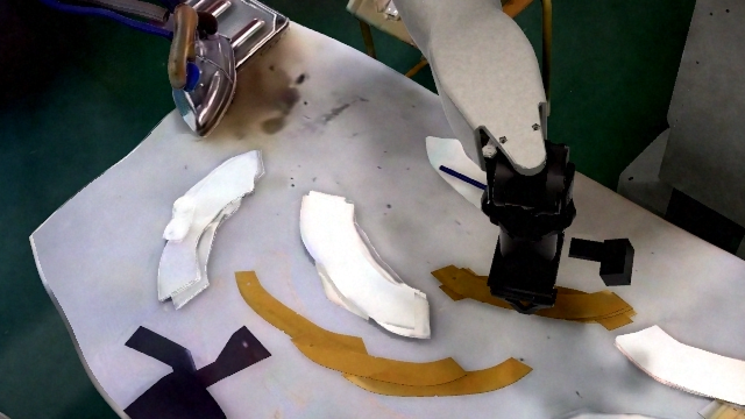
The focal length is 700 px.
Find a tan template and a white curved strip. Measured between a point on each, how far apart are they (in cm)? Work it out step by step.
Tan template: at (323, 350), depth ≈ 86.0 cm
White curved strip: at (731, 371), depth ≈ 76.3 cm
Offset across the image ≈ 45.1 cm
Depth offset = 86.0 − 76.3 = 9.7 cm
Total distance = √(offset across the image² + depth offset²) = √(45.1² + 9.7²) = 46.1 cm
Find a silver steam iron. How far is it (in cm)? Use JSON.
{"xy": [197, 59], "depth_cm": 114.4}
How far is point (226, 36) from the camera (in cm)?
120.7
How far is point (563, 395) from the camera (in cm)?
78.5
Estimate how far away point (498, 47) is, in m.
0.643
